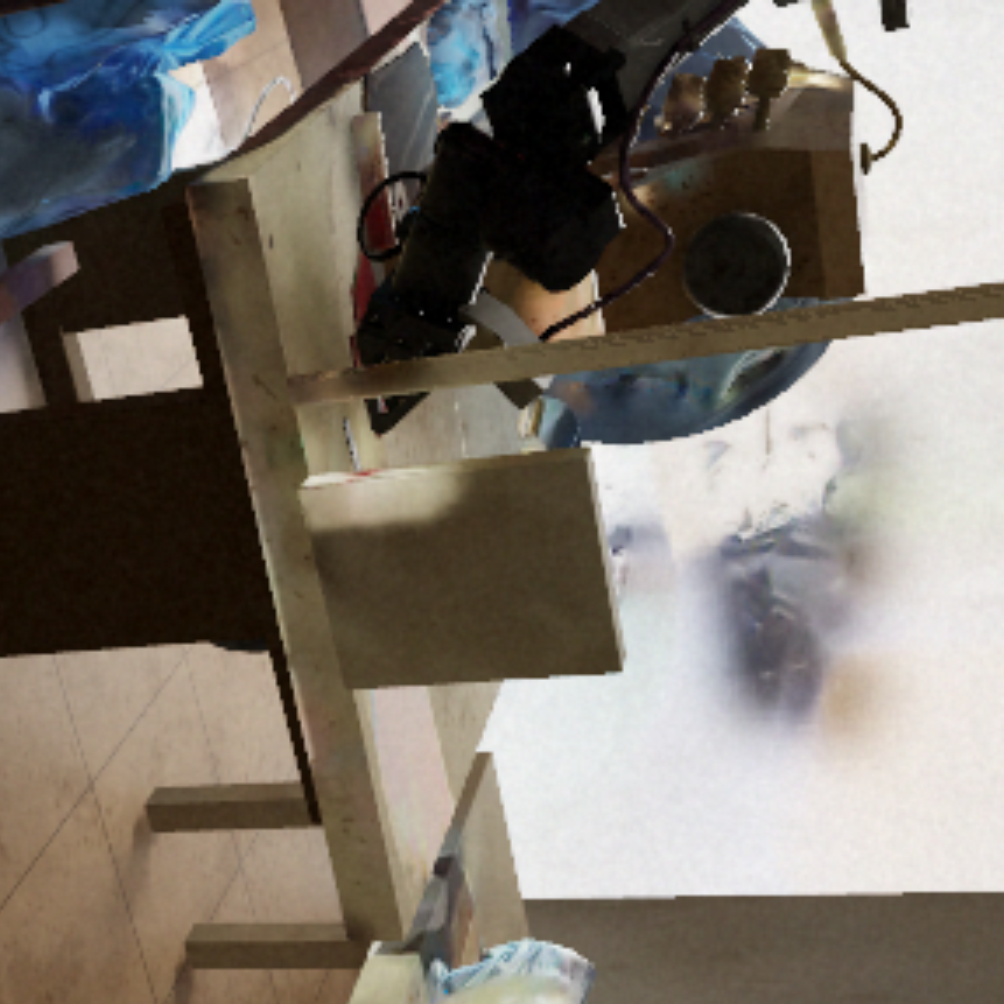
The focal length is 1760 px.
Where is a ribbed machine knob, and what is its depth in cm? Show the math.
Location: (694, 89)
Endpoints: (677, 139), (688, 73)
Size in pixels = √((688 − 677)² + (139 − 73)²) = 67 px
True size ≈ 4.8 cm
Depth = focal length × true size / size in pixels = 1760 × 4.8 / 67 = 126.1 cm
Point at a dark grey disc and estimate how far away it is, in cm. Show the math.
Location: (729, 274)
Endpoints: (682, 265), (786, 265)
Size in pixels = 786 − 682 = 104 px
True size ≈ 7.3 cm
Depth = focal length × true size / size in pixels = 1760 × 7.3 / 104 = 123.5 cm
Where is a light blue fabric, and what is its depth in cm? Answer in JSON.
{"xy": [453, 57], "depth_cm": 159.7}
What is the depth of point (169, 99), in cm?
219.3
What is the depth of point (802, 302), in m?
1.799
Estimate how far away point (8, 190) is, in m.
2.173
